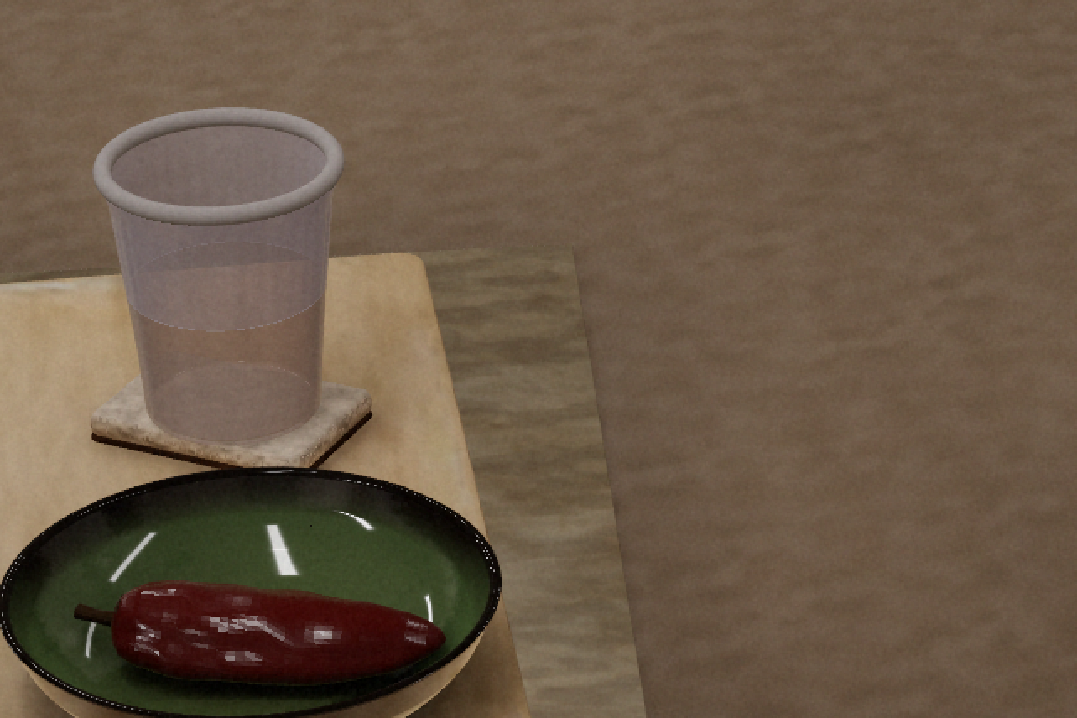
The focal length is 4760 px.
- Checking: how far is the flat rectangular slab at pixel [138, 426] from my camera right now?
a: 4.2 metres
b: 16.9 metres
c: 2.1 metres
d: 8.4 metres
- c
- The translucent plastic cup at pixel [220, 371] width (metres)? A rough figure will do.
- 0.1 metres
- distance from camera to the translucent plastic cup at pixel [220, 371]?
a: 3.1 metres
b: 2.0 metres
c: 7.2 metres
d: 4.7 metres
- b
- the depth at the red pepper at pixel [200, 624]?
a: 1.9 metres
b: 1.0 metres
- a
